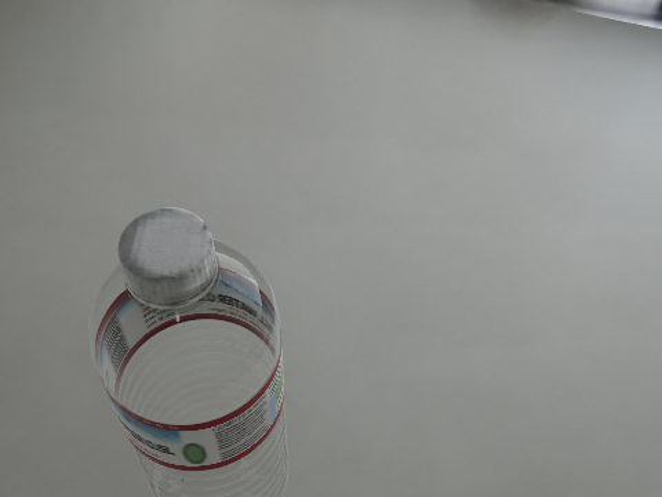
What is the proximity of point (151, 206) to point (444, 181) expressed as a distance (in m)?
0.177

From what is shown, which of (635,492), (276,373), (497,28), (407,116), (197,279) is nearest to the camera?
(197,279)

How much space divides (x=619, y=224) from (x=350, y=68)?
0.669ft

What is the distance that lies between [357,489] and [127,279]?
20.4cm

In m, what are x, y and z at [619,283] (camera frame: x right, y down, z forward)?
(0.161, 0.020, 0.485)

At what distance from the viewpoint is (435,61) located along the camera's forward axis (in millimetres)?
592

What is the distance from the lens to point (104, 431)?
430 mm

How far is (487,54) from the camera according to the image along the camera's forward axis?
1.956 feet

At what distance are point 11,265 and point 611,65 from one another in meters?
0.406

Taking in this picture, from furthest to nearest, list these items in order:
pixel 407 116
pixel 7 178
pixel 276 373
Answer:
pixel 407 116 → pixel 7 178 → pixel 276 373

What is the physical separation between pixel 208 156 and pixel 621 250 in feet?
0.826

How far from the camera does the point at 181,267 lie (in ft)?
0.820

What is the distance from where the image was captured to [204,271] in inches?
10.03

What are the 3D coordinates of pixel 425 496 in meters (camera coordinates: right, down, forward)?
(0.045, 0.117, 0.413)

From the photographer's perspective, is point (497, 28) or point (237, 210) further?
point (497, 28)

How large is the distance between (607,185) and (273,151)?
0.205 meters

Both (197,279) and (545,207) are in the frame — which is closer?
(197,279)

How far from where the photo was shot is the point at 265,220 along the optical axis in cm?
51.0

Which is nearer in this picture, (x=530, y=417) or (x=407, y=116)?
(x=530, y=417)

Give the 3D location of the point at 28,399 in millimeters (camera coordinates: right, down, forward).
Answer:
(-154, 77, 440)

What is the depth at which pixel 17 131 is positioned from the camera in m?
0.550

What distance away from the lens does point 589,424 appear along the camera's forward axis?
0.435 m

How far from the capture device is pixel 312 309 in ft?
1.553
